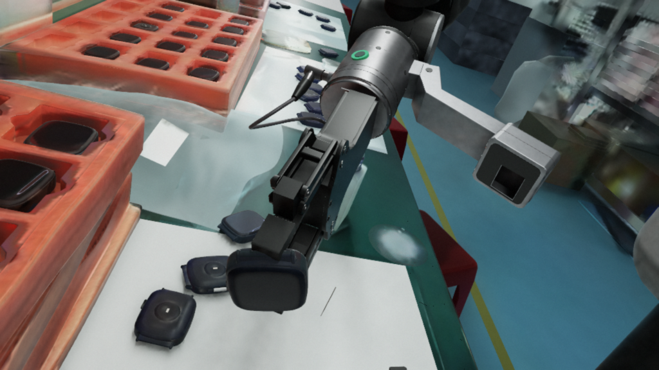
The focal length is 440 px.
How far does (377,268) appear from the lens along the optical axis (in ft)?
1.721

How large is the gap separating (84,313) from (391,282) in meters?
0.311

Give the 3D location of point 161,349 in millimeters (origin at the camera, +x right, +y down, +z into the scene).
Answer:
(-135, 132, 355)

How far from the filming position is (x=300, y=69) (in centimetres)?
105.7

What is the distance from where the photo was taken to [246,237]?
48.2cm

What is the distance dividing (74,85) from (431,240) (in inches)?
35.09

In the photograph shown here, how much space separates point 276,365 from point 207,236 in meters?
0.170

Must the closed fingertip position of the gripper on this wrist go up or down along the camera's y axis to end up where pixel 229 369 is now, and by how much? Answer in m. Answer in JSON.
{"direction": "down", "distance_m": 0.061}

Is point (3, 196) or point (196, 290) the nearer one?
point (3, 196)

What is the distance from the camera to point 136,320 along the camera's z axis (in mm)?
356

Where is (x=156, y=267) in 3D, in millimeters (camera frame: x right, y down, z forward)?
(-166, 79, 424)

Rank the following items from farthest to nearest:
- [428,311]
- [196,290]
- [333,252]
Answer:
[333,252]
[428,311]
[196,290]

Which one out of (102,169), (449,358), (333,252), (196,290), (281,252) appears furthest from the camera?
(333,252)

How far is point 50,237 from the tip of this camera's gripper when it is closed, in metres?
0.176

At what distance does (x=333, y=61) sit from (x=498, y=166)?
0.956m

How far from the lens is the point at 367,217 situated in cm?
61.6

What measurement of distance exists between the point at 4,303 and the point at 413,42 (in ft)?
1.088

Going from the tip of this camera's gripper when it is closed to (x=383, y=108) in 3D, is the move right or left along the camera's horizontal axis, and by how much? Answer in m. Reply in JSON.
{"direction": "right", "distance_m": 0.047}

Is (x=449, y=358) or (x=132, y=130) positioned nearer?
(x=132, y=130)

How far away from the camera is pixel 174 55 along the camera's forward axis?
2.369 ft

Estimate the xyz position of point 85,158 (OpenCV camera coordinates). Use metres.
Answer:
(-0.174, -0.019, 0.316)

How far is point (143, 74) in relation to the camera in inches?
24.72

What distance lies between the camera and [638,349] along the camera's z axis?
0.319 metres

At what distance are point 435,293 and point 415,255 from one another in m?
0.065

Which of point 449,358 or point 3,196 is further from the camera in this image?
point 449,358

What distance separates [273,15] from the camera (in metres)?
1.513

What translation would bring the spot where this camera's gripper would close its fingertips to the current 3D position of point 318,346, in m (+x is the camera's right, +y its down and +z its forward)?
(-0.002, 0.060, 0.216)
